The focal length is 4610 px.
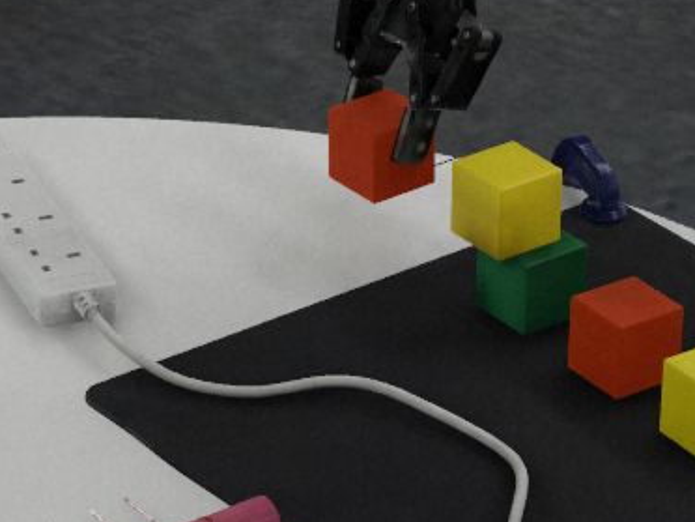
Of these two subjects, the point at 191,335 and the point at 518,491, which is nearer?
the point at 518,491

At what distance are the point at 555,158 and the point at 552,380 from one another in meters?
0.281

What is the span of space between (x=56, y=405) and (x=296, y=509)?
0.189m

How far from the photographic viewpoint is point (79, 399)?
2.783m

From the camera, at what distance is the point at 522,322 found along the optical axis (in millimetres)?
2851

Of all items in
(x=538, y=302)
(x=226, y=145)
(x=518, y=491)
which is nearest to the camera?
(x=518, y=491)

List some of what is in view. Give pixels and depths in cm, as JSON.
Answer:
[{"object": "yellow cube", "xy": [499, 204], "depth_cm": 281.6}, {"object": "blue clamp", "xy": [578, 163], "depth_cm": 302.1}, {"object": "white power strip", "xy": [43, 283], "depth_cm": 286.2}, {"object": "green cube", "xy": [503, 289], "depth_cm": 285.8}, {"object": "red cube", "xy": [354, 139], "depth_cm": 292.2}]

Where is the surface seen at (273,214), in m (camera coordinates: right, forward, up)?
(-0.048, 3.000, 0.030)

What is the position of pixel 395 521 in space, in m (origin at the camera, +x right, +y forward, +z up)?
(0.028, 2.662, -0.150)

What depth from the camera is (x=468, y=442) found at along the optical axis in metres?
2.742

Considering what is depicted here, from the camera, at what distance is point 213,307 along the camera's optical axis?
2887mm

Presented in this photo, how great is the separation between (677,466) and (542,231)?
0.663ft

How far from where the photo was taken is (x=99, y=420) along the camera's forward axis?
2.762 m

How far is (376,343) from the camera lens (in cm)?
284.6

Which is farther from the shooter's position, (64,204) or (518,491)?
(64,204)

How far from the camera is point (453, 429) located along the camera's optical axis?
2755 mm

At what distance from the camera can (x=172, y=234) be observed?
2.972 m

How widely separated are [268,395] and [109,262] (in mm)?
205
